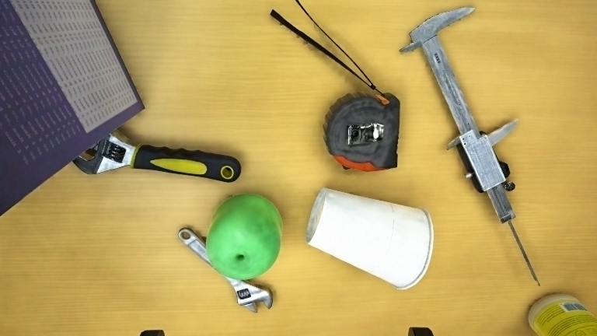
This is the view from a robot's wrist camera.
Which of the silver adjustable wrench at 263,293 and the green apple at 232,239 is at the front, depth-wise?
green apple
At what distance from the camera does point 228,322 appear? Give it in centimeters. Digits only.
45.6
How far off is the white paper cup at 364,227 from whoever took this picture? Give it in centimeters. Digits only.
32.9
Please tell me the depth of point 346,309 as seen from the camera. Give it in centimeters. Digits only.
45.6
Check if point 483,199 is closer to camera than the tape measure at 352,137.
No.
